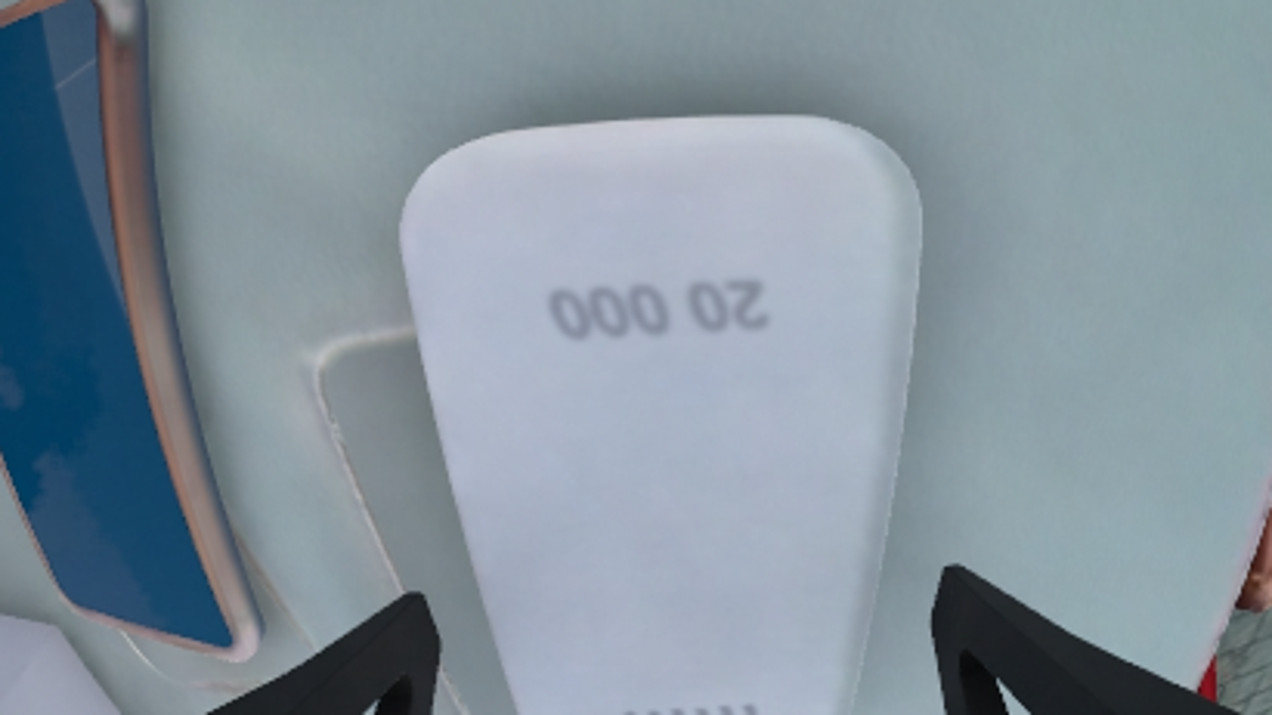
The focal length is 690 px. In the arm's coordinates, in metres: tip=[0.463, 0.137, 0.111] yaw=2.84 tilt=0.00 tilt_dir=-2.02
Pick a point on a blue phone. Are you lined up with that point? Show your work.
Blue phone: at (75, 60)
Spot straight below the gripper: (681, 515)
Gap right in the picture ≈ -0.108 m
Gap up in the picture ≈ 0.109 m
Picture right, in the arm's axes = (cos(yaw), sin(yaw)) = (cos(2.84), sin(2.84)) = (-0.955, 0.297)
Picture up, in the arm's axes = (-sin(yaw), cos(yaw)) = (-0.297, -0.955)
Move = gap right · picture right + gap up · picture up = -0.108 · (-0.955, 0.297) + 0.109 · (-0.297, -0.955) = (0.071, -0.136) m
Target = tip + move = (0.463, 0.137) + (0.071, -0.136) = (0.534, 0.001) m
Length of the move = √(0.071² + (-0.136)²) = 0.153 m
Lined up (within 0.02 m)? 0.153 ≥ 0.02, so no
